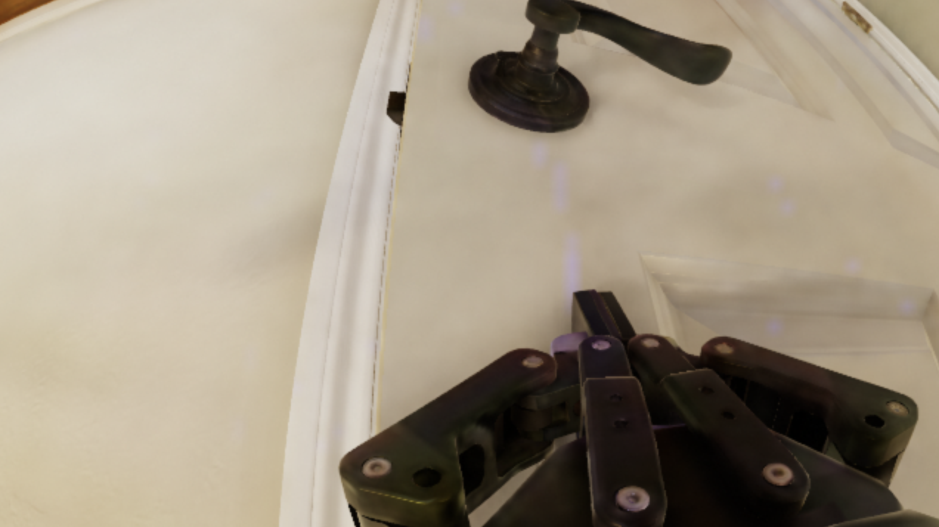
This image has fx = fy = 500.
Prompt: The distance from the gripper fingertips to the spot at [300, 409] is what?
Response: 20.5 cm

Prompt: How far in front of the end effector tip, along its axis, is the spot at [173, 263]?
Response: 19.7 cm

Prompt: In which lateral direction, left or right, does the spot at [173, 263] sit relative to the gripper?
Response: Left

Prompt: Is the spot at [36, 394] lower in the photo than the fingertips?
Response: Yes

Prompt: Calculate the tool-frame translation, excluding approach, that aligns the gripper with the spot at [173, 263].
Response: Left 30.5 cm; down 4.4 cm

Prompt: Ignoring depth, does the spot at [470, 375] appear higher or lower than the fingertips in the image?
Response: Lower

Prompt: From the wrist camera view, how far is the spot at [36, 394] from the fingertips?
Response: 44.4 cm

